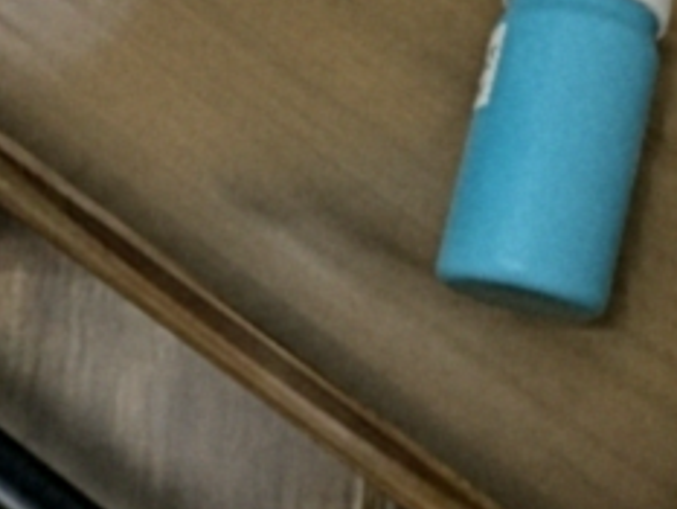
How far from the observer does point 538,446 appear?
0.28 metres

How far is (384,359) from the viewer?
28.7 centimetres

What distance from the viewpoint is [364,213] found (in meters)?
0.29

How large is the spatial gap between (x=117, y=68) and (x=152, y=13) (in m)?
0.02

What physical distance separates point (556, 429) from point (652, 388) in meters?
0.03

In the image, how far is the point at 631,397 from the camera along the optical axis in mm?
281

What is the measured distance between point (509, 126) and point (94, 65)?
119mm

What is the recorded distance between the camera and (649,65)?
264 millimetres

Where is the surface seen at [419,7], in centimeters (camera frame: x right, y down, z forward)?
(2.2, -6.7, 30.5)

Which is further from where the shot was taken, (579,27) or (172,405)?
(172,405)

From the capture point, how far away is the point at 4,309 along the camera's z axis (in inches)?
12.88

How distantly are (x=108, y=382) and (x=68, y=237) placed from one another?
0.10m

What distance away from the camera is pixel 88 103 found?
0.31 metres

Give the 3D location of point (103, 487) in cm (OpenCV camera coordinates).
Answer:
(-6.6, 6.5, 31.5)

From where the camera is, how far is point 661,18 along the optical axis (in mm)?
268
